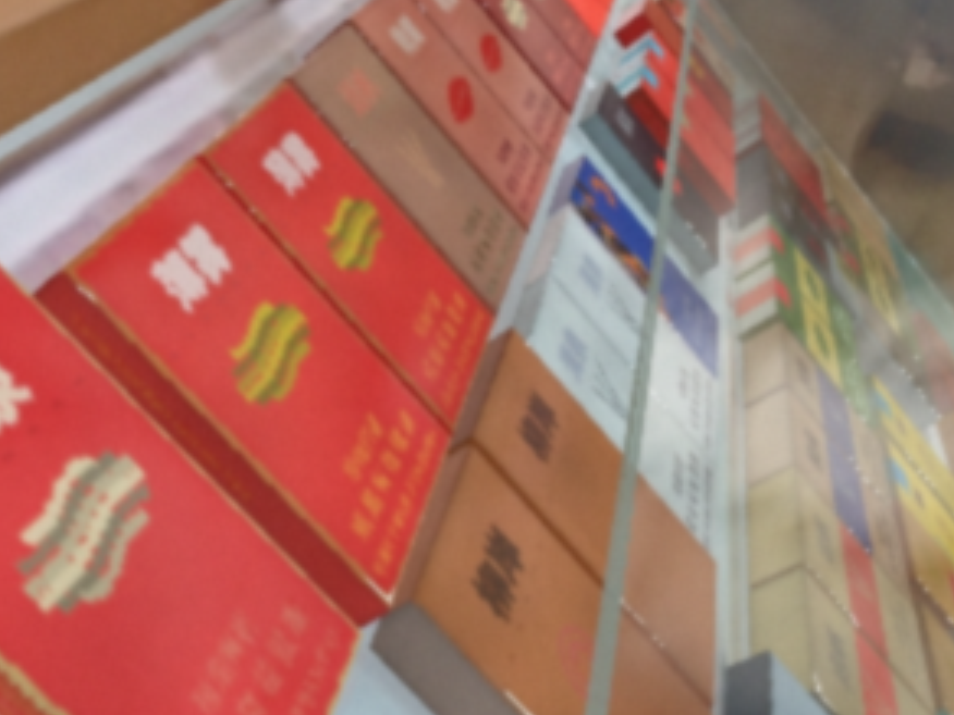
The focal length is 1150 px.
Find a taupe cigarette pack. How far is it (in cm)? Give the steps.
Position in the image: (354, 76)
Edges: (315, 52), (512, 274)
Span in the image = sqrt((512 - 315)^2 + (274 - 52)^2) = 297 px
Actual span ≈ 8.1 cm
Depth = focal length * actual span / span in the image = 1150 * 8.1 / 297 = 31.4 cm
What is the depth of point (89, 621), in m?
0.160
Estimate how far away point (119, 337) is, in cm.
19.0
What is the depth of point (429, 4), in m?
0.388
